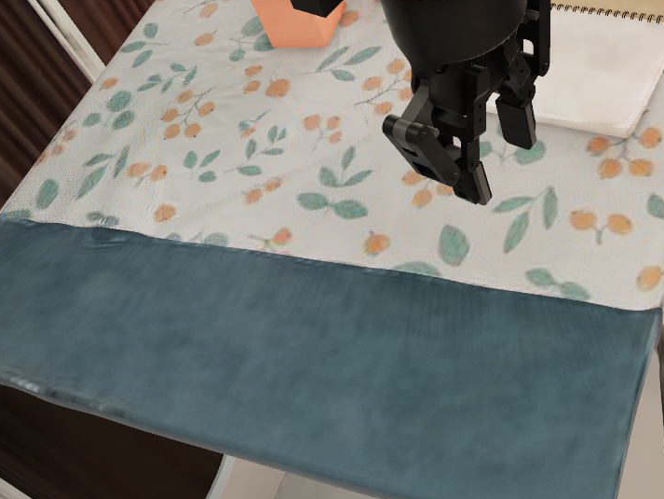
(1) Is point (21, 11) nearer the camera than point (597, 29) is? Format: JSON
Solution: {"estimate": false}
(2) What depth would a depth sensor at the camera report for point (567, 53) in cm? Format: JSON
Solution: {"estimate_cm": 85.2}
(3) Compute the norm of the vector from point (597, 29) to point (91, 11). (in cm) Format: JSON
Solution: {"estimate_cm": 69.8}
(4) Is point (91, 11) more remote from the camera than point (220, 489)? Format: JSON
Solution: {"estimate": false}
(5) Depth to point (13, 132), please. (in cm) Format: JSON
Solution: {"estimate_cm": 106.3}
